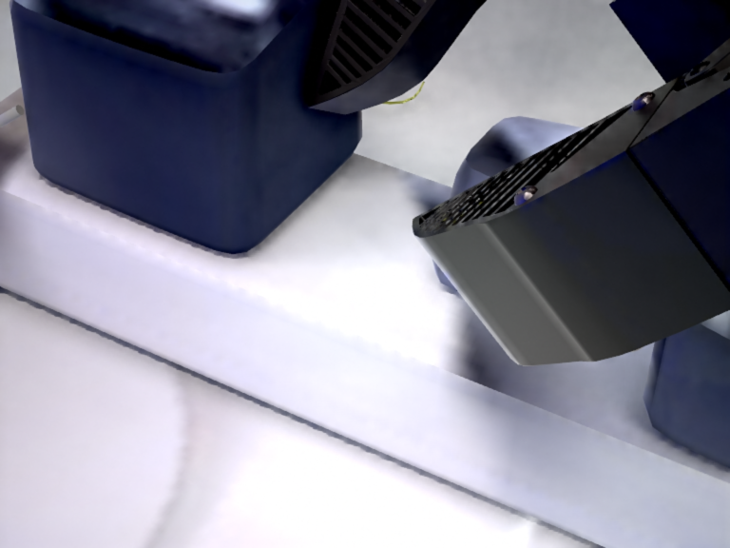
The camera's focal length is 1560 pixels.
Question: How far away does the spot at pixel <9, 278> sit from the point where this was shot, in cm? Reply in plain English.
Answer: The depth is 36.3 centimeters.

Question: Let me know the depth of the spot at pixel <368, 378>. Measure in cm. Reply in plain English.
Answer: Close to 32.0 centimeters.

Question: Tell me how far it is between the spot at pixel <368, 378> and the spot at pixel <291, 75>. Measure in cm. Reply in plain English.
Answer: Somewhere around 6.5 centimeters.

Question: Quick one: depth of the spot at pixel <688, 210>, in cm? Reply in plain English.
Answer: Depth: 20.9 centimeters.

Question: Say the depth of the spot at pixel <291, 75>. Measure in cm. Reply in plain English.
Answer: The spot at pixel <291, 75> sits about 32.2 centimeters away.

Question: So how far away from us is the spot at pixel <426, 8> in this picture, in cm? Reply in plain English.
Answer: I'd estimate 31.9 centimeters.

